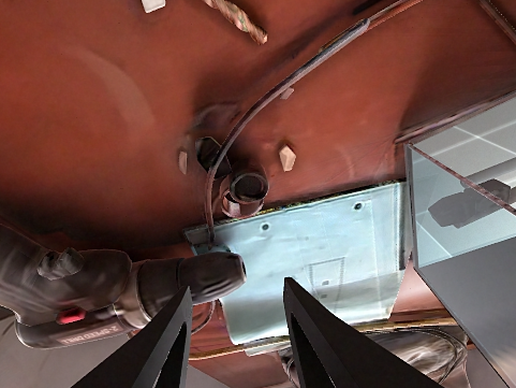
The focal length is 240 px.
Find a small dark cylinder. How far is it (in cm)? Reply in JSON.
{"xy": [242, 187], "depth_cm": 15.1}
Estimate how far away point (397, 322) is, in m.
0.299
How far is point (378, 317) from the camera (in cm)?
30.0
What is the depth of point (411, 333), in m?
0.314
